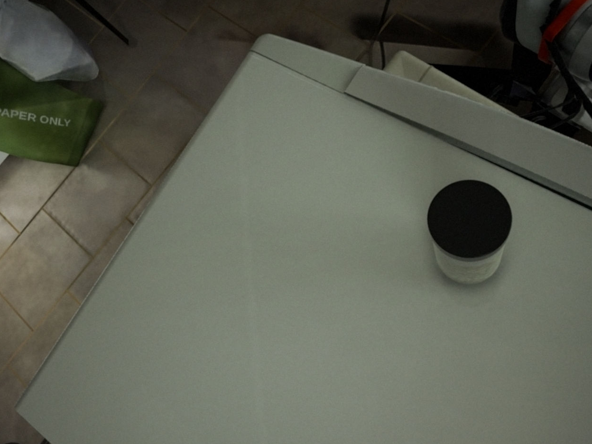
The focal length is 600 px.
the surface at (x=98, y=224) camera depth	78.8 inches
the surface at (x=297, y=272) range from camera	17.5 inches
depth to the green paper bag seen at (x=62, y=116)	77.4 inches
the surface at (x=590, y=138) camera distance	64.2 inches
